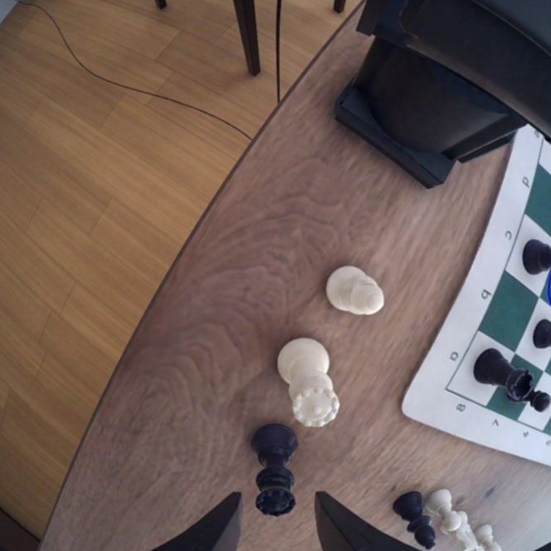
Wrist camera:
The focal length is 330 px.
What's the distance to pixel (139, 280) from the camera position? 89.7 centimetres.
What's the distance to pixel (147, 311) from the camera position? 16.0 centimetres.
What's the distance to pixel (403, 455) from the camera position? 16.9 centimetres.
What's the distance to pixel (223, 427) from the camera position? 16.5 centimetres.
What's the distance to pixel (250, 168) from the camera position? 15.5 centimetres.
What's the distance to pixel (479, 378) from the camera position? 15.8 centimetres.
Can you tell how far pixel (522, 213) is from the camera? 15.6 centimetres.
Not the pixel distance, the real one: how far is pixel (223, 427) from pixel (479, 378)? 14.9 centimetres.
